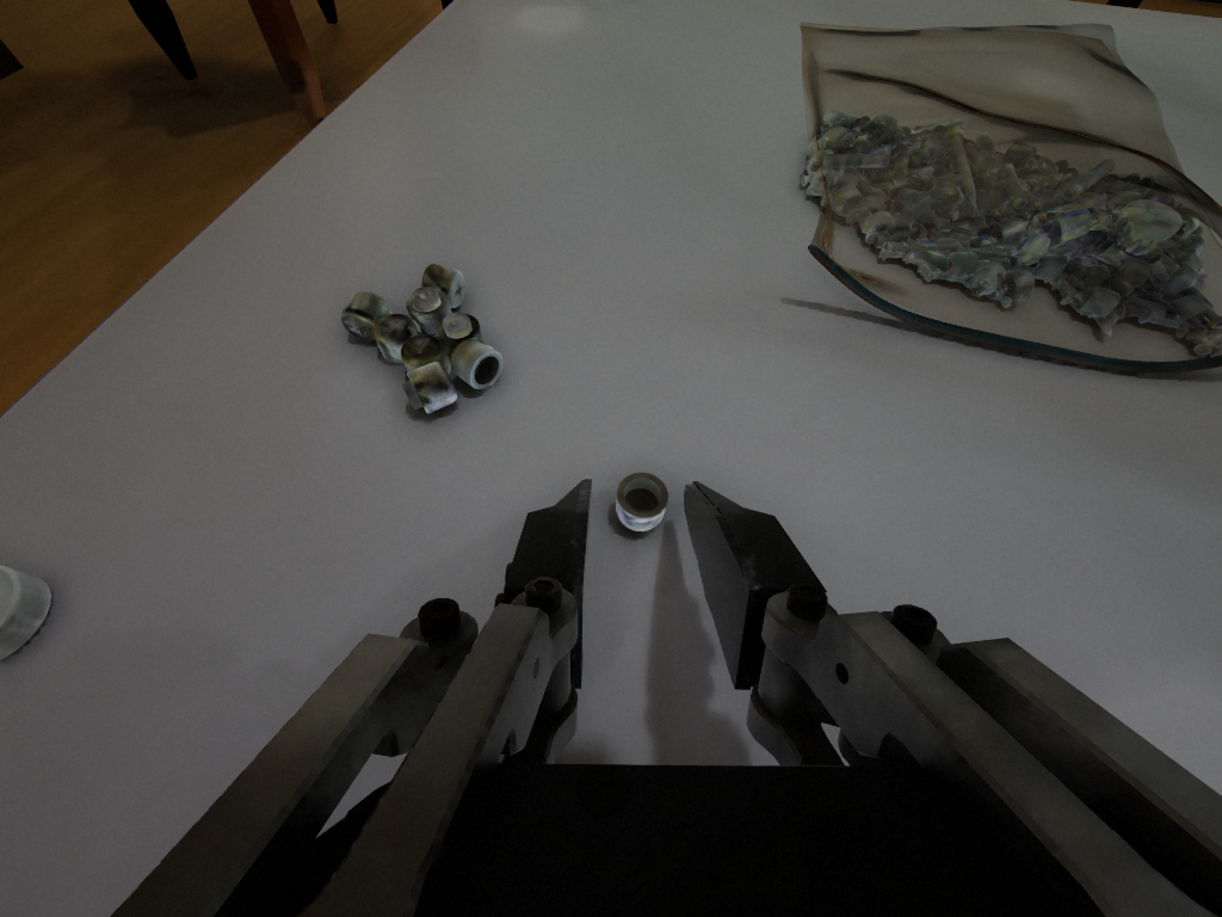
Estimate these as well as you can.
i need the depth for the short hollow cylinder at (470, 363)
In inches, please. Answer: 6.4 in, roughly.
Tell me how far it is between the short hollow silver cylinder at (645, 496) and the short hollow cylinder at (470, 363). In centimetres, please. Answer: Straight line: 7.2 cm.
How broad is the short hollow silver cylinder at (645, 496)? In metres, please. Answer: It measures about 0.015 m.
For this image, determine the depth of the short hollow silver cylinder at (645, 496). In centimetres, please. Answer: The depth is 14.9 cm.
